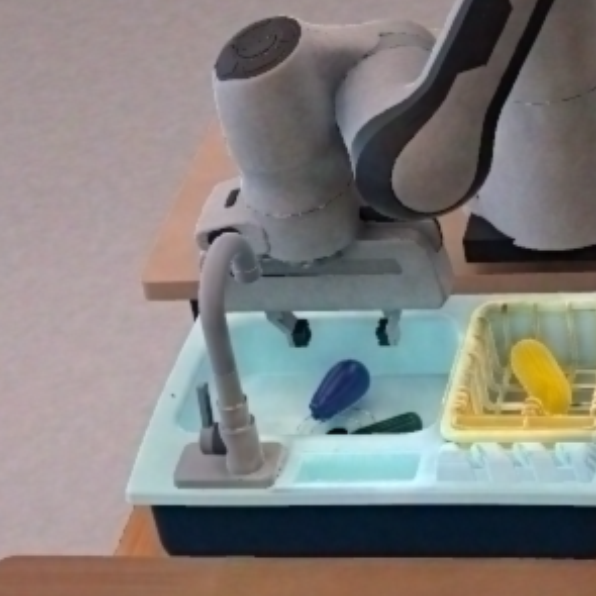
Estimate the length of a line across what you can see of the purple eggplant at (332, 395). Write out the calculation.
Real size: about 6.0 cm
Opposite edges: (311, 417), (363, 365)
Size in the image = sqrt((363 - 311)^2 + (417 - 365)^2) = 74 px
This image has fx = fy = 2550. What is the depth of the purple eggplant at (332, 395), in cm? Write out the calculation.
Distance from the camera = focal length * real size / size in the image = 2550 * 6.0 / 74 = 206.8 cm
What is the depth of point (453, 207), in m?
1.853
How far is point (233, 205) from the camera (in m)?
1.986
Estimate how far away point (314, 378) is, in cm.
213.1
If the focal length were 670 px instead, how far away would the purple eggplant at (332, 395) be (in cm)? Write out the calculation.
Distance from the camera = focal length * real size / size in the image = 670 * 6.0 / 74 = 54.3 cm
